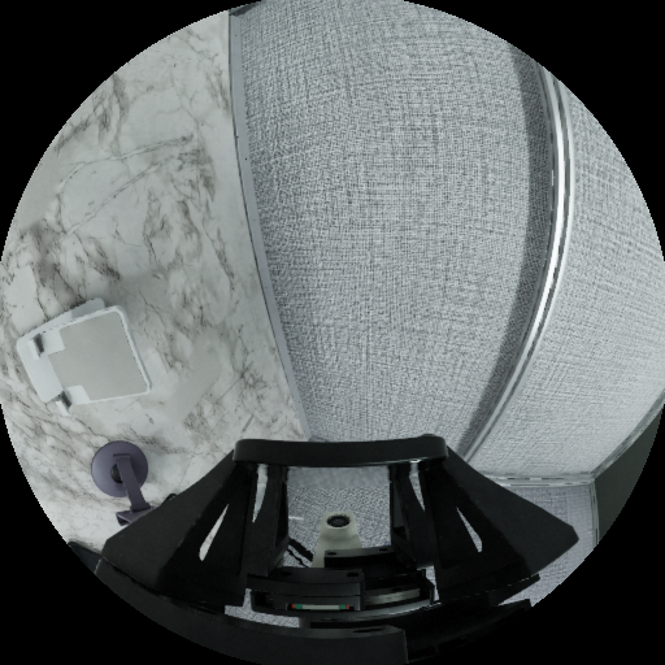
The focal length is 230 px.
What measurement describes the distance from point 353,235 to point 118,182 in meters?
0.335

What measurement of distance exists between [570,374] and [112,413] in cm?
72.0

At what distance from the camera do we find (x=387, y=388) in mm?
497

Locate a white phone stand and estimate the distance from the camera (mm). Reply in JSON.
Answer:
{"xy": [105, 360], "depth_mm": 102}

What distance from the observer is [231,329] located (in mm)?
347

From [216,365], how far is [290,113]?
0.423 metres

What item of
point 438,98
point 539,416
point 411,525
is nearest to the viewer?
point 411,525

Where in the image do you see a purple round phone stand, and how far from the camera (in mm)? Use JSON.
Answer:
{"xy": [126, 466], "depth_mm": 162}

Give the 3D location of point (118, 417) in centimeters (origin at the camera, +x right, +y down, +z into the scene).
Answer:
(-24.5, 9.7, 17.6)

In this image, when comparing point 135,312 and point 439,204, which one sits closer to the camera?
point 135,312

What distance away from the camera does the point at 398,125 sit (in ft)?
0.741

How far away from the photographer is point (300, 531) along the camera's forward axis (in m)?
0.479

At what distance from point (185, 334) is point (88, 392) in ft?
0.559

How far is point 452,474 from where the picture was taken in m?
0.061

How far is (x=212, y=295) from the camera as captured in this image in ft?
0.987

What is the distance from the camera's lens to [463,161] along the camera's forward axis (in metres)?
0.222

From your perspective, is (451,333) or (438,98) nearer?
(438,98)

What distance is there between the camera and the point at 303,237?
1.237 ft

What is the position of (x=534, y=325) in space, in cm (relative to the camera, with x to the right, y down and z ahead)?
(29.0, -1.0, 24.8)
